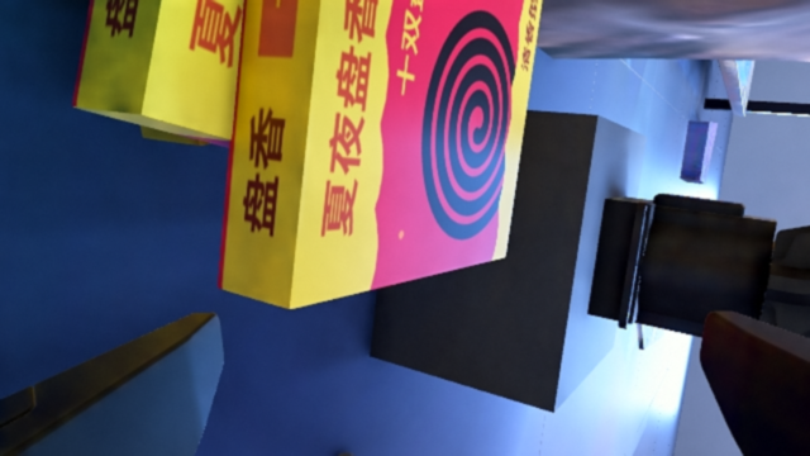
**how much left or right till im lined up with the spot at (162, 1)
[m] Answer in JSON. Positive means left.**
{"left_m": 0.058}

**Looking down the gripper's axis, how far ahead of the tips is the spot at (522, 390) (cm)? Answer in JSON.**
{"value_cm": 16.3}

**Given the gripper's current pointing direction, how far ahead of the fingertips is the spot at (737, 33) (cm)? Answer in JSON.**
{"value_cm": 32.2}

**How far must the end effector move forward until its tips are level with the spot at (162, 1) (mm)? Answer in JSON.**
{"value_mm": 31}

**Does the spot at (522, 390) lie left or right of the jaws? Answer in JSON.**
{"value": "right"}

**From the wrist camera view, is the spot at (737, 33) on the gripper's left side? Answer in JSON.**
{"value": false}

